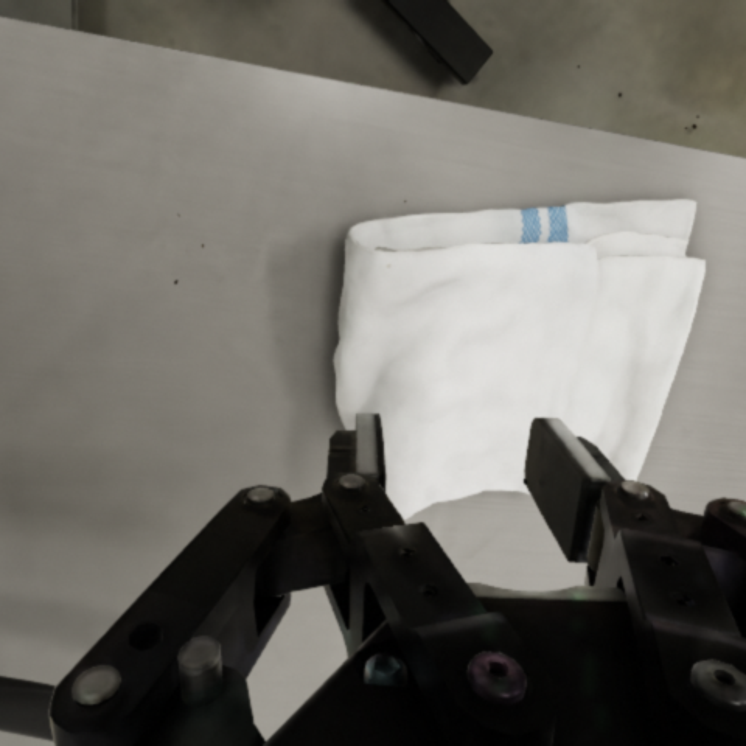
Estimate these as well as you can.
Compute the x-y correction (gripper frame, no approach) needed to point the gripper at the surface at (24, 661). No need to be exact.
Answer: Left by 23cm and down by 22cm
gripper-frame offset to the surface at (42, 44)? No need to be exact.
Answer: Left by 15cm, up by 12cm and forward by 12cm
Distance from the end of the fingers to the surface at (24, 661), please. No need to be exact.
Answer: About 34cm
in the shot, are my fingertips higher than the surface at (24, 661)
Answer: Yes
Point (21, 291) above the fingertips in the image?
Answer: Yes
